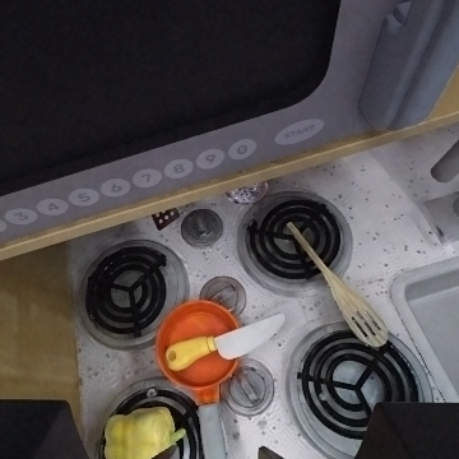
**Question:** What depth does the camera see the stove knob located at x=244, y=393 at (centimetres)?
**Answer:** I'd estimate 35 cm.

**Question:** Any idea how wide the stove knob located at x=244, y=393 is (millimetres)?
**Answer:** Close to 37 mm.

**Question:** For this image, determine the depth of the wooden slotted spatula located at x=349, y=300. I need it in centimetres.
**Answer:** I'd say 36 cm.

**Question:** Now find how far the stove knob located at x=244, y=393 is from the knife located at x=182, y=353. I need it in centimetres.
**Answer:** Around 7 cm.

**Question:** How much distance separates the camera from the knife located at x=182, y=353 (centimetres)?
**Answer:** About 35 cm.

